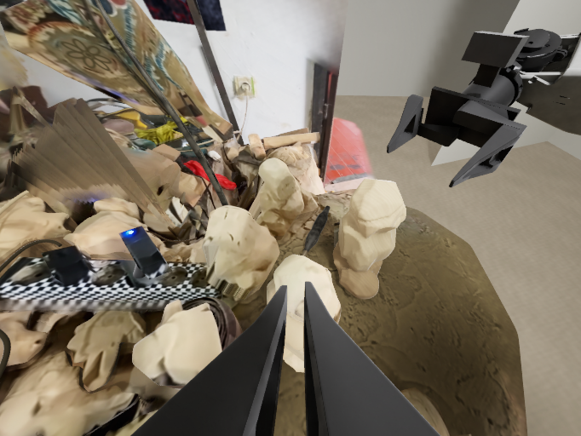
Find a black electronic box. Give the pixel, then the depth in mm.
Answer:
(149, 257), 301 mm

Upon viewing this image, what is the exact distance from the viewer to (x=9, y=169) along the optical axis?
1.563 feet

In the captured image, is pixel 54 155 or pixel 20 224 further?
pixel 54 155

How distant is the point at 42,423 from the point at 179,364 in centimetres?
18.7

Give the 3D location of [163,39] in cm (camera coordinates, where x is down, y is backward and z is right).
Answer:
(-22.5, -26.8, -15.8)

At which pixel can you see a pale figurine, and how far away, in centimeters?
[371, 213], 24.8 centimeters

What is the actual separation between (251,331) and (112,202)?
0.503 meters

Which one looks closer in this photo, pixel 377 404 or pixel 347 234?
pixel 377 404

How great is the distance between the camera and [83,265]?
1.088ft

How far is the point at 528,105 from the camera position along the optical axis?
0.279 metres

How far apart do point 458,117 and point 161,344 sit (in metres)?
0.425

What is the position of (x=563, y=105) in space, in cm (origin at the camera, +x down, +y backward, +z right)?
(-14.8, -25.3, 35.6)

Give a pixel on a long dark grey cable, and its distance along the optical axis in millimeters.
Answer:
(202,161), 276 millimeters

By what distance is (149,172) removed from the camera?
541 mm

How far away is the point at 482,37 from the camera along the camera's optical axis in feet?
0.647

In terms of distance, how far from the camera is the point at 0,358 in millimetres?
276

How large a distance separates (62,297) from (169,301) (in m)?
0.136

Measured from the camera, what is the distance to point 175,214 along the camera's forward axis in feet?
1.795

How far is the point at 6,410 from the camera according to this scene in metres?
0.259

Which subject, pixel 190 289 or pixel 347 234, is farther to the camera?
pixel 190 289
